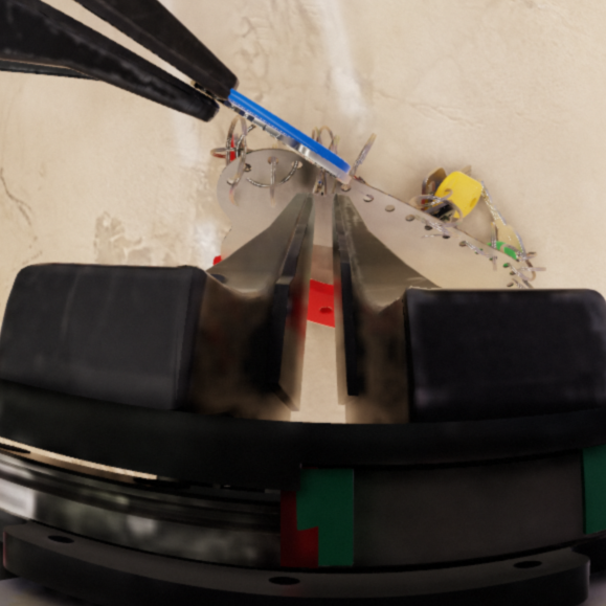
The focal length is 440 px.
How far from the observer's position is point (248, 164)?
0.471 feet

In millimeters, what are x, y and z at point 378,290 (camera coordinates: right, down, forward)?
(13, -2, 73)

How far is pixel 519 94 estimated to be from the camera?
205 millimetres

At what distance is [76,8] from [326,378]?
286 mm

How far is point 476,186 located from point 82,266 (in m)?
0.207

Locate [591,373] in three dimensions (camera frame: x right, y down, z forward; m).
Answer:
(0.024, 0.007, 0.032)

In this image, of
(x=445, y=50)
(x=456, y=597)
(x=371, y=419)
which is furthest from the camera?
(x=445, y=50)

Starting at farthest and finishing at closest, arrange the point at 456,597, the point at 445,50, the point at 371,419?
the point at 445,50, the point at 371,419, the point at 456,597

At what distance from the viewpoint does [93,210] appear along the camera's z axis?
9.57 inches

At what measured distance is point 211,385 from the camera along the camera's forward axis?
0.133 feet

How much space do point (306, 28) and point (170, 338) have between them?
233 millimetres

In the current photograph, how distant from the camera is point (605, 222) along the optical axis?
215 millimetres

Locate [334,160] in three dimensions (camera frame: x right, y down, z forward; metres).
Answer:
(0.007, -0.034, 0.102)

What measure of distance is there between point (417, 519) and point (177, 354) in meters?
0.022

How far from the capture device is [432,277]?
0.193 meters

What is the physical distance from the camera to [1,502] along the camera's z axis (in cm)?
3.5

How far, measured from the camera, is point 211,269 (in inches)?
3.30

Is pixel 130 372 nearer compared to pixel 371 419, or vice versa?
pixel 130 372

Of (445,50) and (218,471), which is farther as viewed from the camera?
(445,50)

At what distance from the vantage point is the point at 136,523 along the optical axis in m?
0.035

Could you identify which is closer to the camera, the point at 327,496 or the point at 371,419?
the point at 327,496

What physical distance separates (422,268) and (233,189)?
0.295ft

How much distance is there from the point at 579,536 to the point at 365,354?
4.2cm
